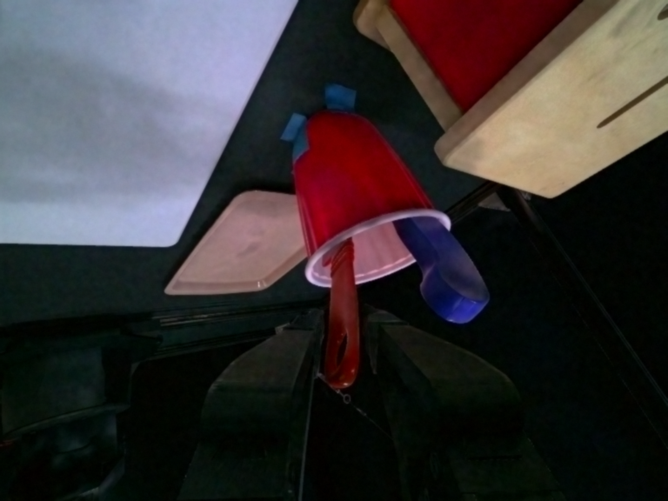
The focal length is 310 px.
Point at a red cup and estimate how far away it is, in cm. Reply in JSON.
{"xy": [342, 173], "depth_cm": 18.4}
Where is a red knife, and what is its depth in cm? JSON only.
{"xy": [347, 318], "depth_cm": 12.6}
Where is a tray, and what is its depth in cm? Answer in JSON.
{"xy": [263, 233], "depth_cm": 34.6}
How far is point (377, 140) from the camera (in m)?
0.20
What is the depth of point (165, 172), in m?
0.22
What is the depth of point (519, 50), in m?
0.11
